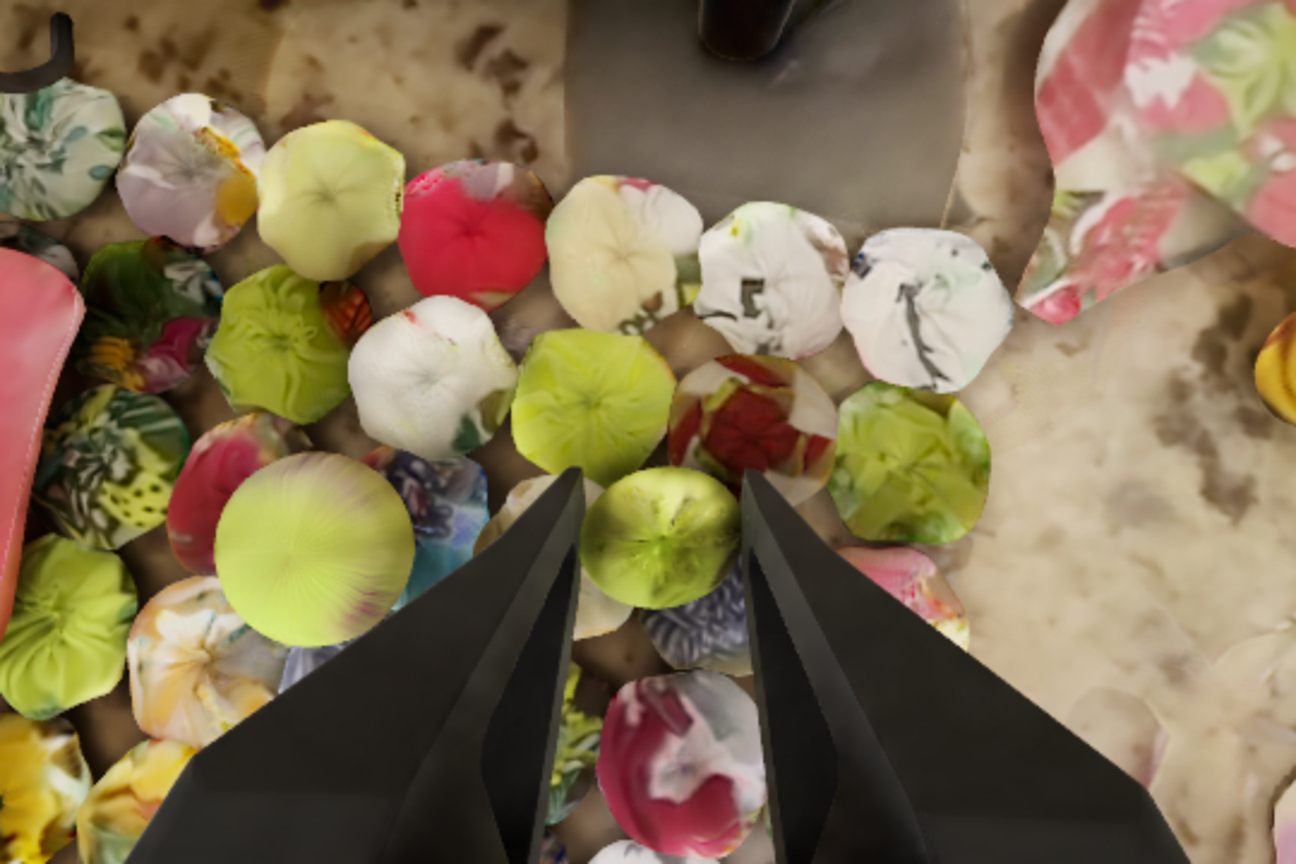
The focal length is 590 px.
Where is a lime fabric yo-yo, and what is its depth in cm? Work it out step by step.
Position in the image: (291, 582)
Edge pixels: (291, 456), (338, 642)
Apparent size = sqrt((338 - 291)^2 + (642 - 456)^2) = 192 px
Actual size: about 3.5 cm
Distance from the camera = focal length * actual size / apparent size = 590 * 3.5 / 192 = 10.8 cm
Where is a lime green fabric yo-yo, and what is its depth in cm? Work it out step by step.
Position in the image: (682, 522)
Edge pixels: (581, 537), (741, 537)
Apparent size = 741 - 581 = 160 px
Actual size: about 3.0 cm
Distance from the camera = focal length * actual size / apparent size = 590 * 3.0 / 160 = 11.1 cm
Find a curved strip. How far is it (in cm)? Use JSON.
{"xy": [61, 22], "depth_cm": 5.1}
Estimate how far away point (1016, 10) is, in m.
0.144
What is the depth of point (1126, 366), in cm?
13.4
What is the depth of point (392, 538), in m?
0.106
